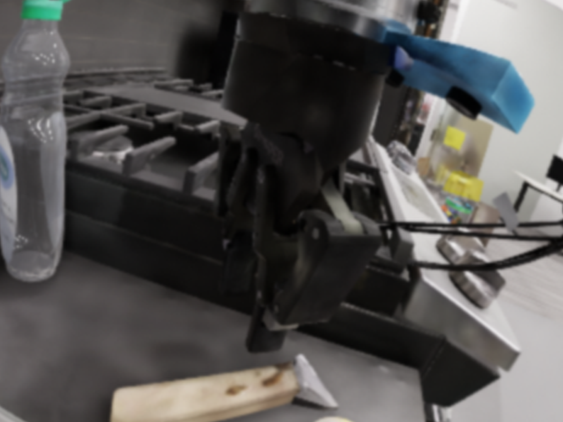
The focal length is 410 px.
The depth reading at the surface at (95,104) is 52.6 centimeters.
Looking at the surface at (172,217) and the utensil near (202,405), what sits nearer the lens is the utensil near (202,405).
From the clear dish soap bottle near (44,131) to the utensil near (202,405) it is 21.3 centimeters.
